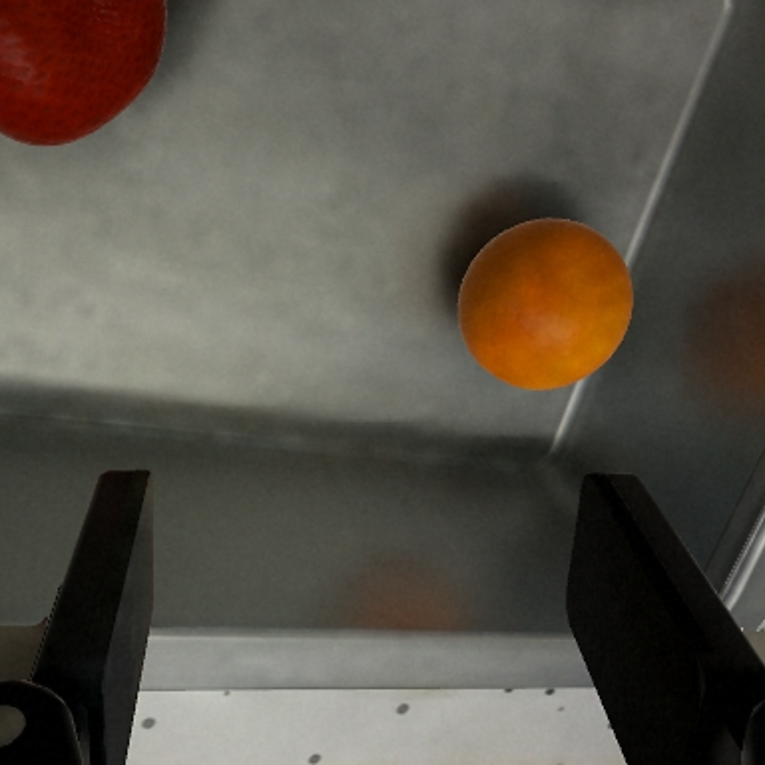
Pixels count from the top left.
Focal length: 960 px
How wide is the orange fruit seen at (558, 317), so I know how far to open the claw? Reply in plain English.
Answer:
Somewhere near 41 millimeters.
For this image, determine the depth of the orange fruit seen at (558, 317). Reply in plain English.
Answer:
220 millimeters from the camera.
